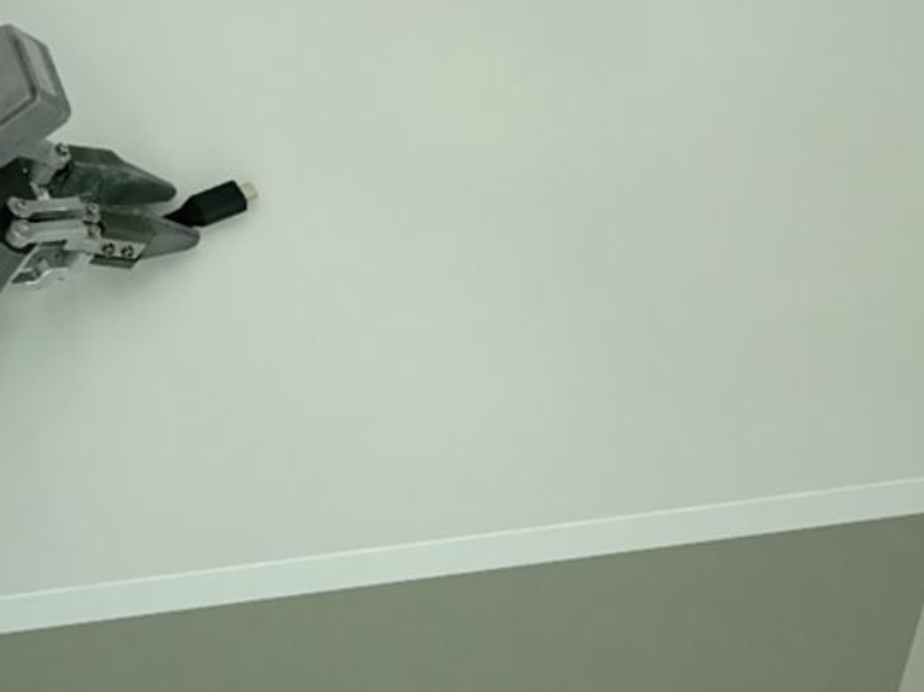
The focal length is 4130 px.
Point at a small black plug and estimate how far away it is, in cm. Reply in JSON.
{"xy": [194, 214], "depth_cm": 172.4}
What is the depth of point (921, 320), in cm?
172.5
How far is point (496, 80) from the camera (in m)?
1.794
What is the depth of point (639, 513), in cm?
165.3
